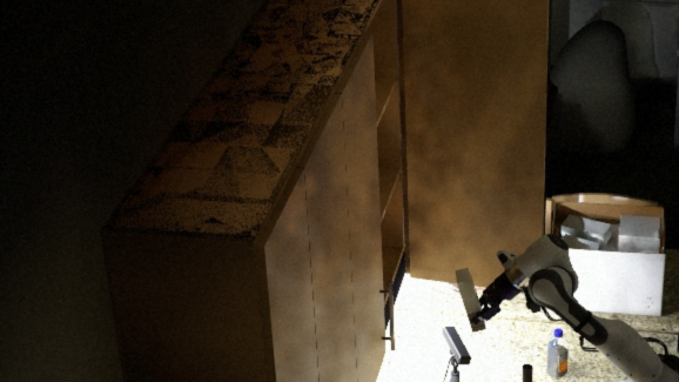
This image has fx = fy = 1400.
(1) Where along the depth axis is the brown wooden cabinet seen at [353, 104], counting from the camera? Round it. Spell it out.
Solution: Three hundred thirty-four centimetres
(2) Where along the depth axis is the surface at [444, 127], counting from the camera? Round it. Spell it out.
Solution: Four hundred four centimetres
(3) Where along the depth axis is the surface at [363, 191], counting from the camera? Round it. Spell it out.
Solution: Three hundred fifty-three centimetres
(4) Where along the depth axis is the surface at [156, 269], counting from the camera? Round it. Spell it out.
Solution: Two hundred seventy-three centimetres
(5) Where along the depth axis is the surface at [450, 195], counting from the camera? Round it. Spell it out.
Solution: Four hundred fifteen centimetres
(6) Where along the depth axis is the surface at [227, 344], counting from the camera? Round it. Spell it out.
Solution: Two hundred seventy-eight centimetres
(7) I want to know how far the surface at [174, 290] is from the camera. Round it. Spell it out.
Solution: Two hundred seventy-four centimetres
